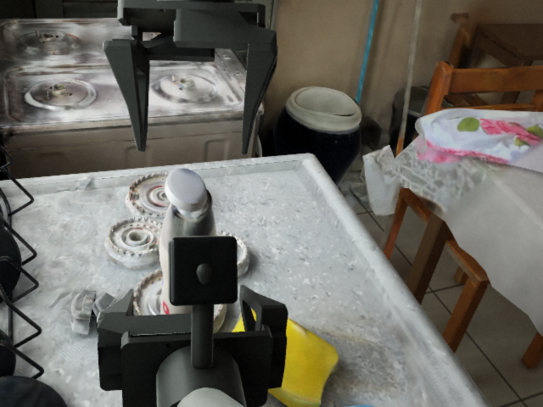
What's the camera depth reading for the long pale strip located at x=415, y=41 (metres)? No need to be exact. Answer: 2.2
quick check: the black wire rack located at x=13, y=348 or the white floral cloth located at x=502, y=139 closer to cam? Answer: black wire rack
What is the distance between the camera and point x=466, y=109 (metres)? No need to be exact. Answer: 1.4
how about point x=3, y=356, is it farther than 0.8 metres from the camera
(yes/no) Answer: No.
